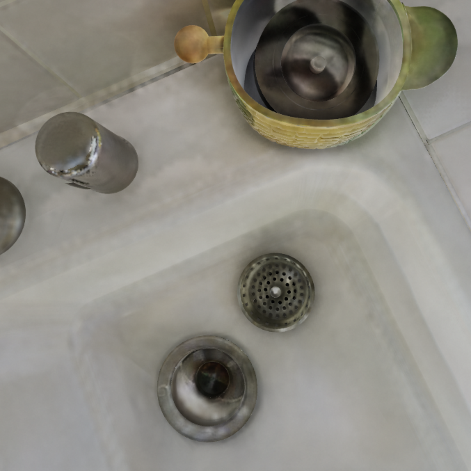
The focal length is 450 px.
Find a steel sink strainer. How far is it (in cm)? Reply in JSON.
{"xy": [280, 293], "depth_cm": 47.6}
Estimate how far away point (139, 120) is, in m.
0.34
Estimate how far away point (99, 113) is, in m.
0.34
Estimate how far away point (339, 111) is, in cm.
27.8
